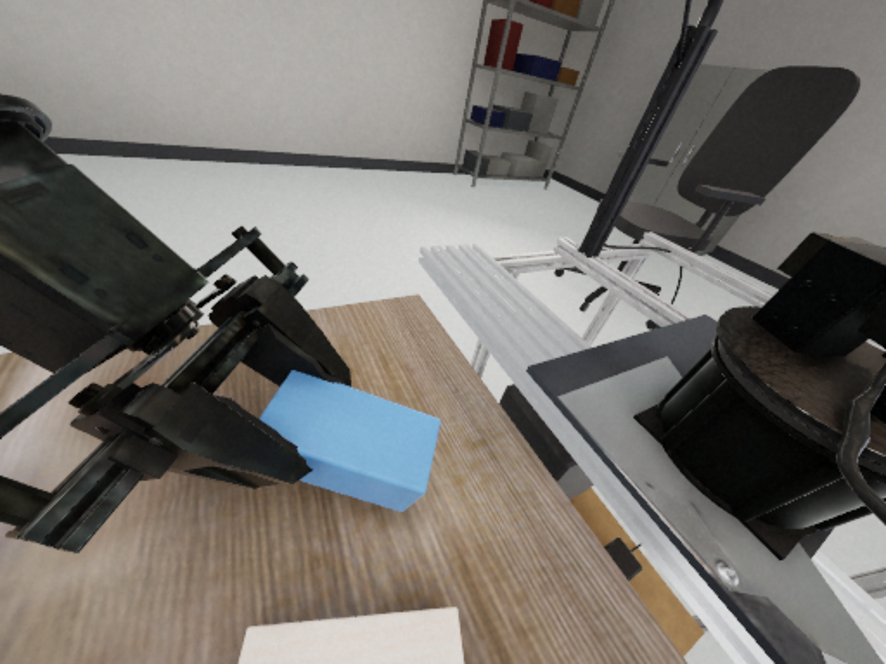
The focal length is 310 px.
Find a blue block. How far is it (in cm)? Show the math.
Pixel: (378, 445)
Edges: (263, 414), (430, 466)
Span in pixels = √((430 - 263)² + (466 - 414)²) = 175 px
True span ≈ 6.1 cm
Depth = focal length · true span / span in pixels = 310 · 6.1 / 175 = 10.8 cm
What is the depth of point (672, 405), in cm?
19.7
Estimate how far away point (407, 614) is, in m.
0.093
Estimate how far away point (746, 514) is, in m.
0.157
